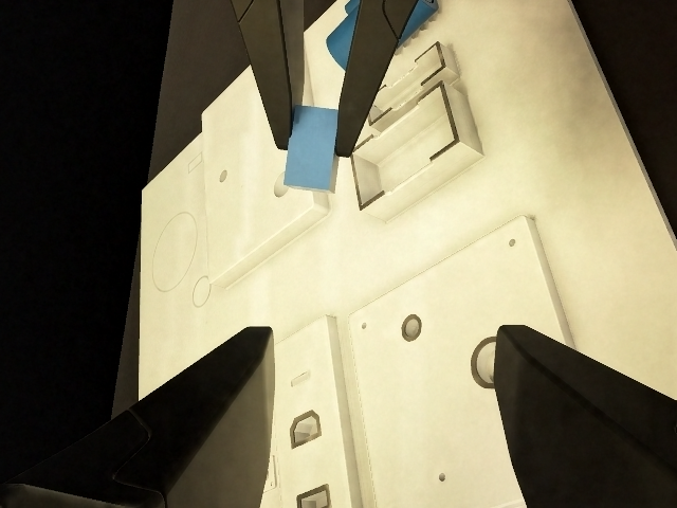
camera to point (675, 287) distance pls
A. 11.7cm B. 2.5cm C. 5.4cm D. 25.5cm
D

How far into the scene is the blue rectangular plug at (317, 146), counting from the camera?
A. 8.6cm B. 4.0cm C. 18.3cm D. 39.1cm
C

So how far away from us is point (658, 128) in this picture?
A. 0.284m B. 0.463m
A

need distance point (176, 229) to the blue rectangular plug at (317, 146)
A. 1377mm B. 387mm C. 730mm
B

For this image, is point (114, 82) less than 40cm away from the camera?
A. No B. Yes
A

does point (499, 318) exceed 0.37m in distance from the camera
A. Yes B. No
B

